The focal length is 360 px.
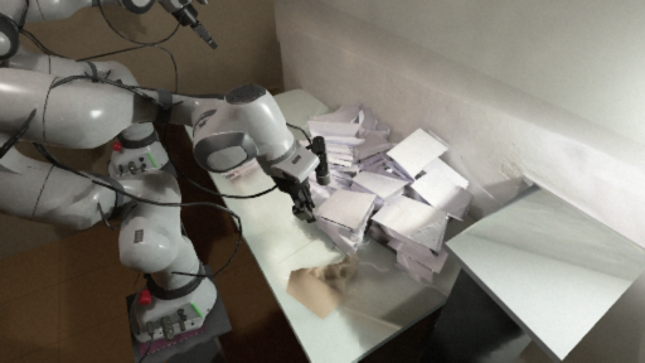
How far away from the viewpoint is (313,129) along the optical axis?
1.365 m

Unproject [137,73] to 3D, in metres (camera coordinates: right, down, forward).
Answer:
(-0.918, -0.536, 1.768)

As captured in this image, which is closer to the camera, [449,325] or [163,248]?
[163,248]

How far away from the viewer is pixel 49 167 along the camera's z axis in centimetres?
64.7

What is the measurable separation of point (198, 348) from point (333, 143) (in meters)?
0.821

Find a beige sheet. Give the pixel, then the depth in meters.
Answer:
[315, 286], 1.024 meters

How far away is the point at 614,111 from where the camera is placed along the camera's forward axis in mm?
768

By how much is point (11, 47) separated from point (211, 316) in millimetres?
892

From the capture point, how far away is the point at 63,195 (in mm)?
635

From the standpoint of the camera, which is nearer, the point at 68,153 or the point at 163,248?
the point at 163,248

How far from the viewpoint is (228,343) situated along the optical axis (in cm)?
164.6

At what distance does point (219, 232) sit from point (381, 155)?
49.99 inches

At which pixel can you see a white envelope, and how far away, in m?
(417,149), 1.188 m

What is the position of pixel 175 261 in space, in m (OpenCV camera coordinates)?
(-0.322, 0.175, 0.779)

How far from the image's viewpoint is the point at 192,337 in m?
0.919

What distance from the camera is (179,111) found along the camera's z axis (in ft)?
2.271

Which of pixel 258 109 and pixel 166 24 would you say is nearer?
pixel 258 109

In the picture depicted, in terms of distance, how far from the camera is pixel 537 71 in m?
0.872

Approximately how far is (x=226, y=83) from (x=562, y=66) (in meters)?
1.652
